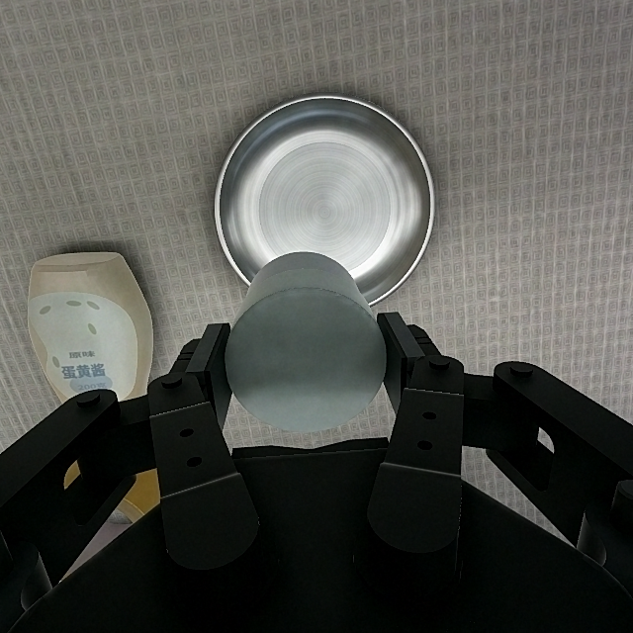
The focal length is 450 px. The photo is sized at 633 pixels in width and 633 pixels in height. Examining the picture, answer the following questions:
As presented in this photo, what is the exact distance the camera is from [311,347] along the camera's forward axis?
0.139 meters

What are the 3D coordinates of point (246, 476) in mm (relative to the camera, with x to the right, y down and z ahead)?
(-13, 29, 80)

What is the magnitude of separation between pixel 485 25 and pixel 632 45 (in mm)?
90

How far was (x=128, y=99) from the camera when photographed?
26.9cm

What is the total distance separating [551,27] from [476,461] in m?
0.307

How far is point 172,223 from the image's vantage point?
0.295 meters

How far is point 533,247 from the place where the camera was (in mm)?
306

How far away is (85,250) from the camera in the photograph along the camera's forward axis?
30.1cm

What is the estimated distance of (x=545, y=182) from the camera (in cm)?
29.1

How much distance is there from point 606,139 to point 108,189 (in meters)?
0.319

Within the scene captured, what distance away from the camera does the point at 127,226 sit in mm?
295

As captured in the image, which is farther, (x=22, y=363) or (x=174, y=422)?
(x=22, y=363)

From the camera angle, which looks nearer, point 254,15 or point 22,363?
point 254,15

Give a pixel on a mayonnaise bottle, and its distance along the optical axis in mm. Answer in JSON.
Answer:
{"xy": [106, 316], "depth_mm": 271}

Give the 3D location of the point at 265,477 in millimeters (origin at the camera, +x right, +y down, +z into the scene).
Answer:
(-9, 29, 80)

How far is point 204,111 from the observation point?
272 mm

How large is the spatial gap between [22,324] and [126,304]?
101mm

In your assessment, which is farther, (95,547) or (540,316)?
(95,547)
